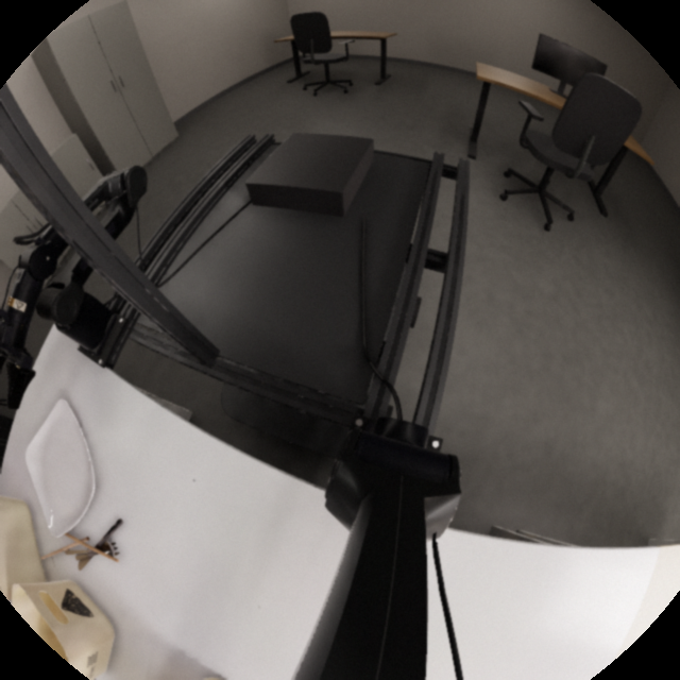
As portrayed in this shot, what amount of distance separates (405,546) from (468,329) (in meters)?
1.277

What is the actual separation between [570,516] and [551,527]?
113 mm

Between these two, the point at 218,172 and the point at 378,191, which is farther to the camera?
the point at 218,172

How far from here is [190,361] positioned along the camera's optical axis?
0.469 metres

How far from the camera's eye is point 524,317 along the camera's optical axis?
49.46 inches

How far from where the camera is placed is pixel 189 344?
0.381 m

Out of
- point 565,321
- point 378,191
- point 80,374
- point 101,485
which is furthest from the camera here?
point 565,321

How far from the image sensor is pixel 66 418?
0.389 m

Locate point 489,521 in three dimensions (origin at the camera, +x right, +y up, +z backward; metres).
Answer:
(0.595, -0.722, -0.896)

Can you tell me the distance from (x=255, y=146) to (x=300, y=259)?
50.5 centimetres

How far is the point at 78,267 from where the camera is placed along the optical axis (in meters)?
0.363

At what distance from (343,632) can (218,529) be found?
365mm

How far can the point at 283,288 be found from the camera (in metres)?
0.512

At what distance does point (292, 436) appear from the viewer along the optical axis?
912 mm

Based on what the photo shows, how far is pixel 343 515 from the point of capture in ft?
0.555

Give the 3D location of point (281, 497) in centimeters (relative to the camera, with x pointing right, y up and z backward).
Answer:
(-7.9, -21.1, -34.5)

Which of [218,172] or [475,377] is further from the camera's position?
[475,377]
